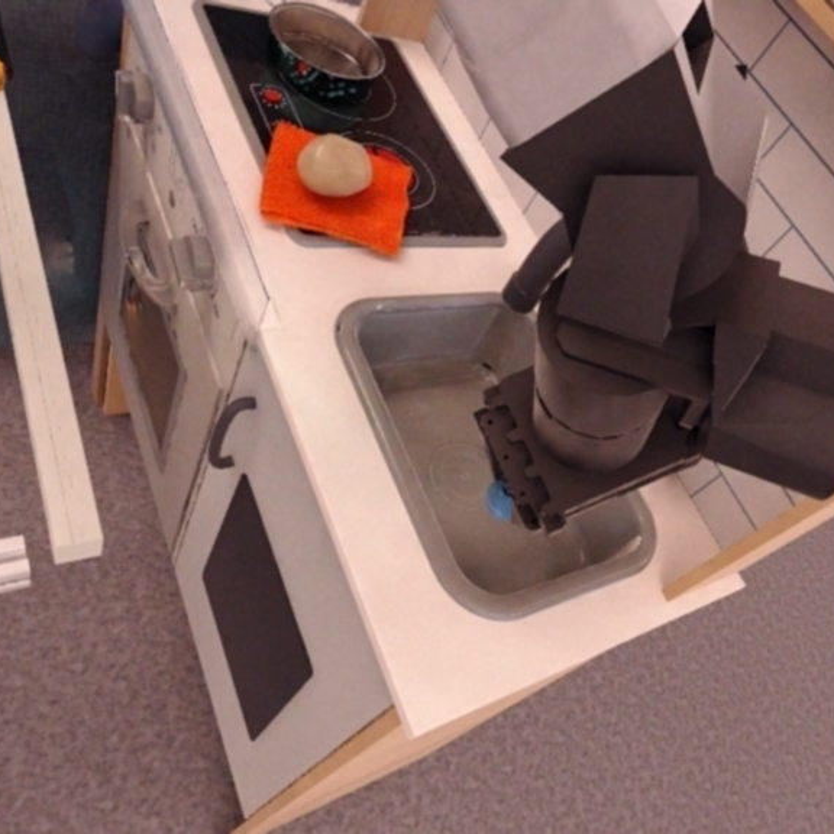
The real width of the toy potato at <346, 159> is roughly 5.3cm.
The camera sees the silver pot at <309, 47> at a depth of 65.6cm.
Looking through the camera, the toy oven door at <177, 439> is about 69.3cm away.
